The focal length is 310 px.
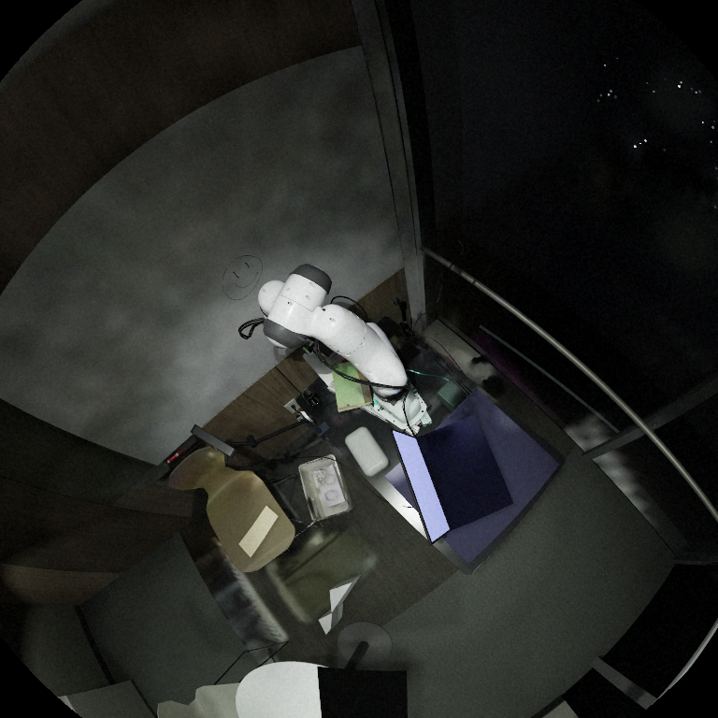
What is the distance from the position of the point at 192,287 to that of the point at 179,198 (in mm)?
343

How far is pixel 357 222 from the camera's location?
4.348 ft

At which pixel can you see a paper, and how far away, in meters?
(251, 541), 1.296 meters

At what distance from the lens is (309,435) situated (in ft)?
7.62

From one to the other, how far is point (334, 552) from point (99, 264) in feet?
6.91

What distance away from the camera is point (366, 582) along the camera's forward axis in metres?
1.73

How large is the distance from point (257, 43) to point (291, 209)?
0.64 m

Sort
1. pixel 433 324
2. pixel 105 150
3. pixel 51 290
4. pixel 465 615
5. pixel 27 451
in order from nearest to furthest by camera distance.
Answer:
pixel 105 150
pixel 51 290
pixel 27 451
pixel 465 615
pixel 433 324

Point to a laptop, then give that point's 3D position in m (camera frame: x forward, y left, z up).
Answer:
[455, 462], at (1.004, -0.334, -0.357)

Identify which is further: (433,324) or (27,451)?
(433,324)

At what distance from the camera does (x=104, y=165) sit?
1.777 feet

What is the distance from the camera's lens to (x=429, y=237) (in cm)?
176.2

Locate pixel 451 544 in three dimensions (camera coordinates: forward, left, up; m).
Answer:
(0.887, -0.308, -0.620)

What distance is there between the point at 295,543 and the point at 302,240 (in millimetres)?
1966

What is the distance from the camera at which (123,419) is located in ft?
3.72

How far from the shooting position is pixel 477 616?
1.45 meters

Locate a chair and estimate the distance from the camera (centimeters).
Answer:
(248, 498), 141.5 centimeters

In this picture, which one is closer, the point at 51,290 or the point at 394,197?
the point at 51,290

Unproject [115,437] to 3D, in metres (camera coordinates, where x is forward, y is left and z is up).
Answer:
(1.149, 1.169, -0.375)

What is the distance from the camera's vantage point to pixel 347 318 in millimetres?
725
